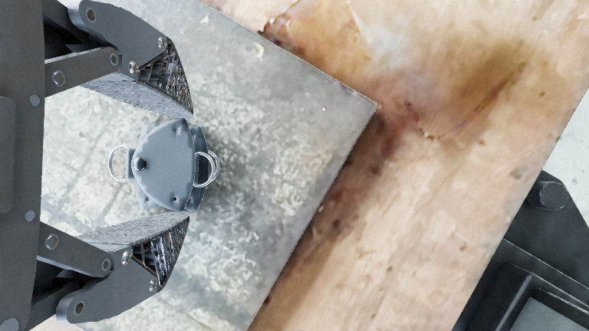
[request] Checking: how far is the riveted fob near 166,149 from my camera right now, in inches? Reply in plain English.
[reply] Estimated at 7.8 inches.
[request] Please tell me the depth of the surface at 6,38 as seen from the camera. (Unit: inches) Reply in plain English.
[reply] Maybe 2.6 inches.
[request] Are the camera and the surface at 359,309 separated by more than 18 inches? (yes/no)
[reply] No.
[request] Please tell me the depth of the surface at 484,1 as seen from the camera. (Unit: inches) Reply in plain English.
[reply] Roughly 9.1 inches from the viewpoint.
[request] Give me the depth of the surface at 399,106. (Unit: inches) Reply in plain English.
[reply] Roughly 9.2 inches from the viewpoint.
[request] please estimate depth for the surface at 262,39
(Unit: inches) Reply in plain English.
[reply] Approximately 8.8 inches.
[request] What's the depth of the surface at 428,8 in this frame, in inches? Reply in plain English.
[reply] About 9.2 inches from the camera.
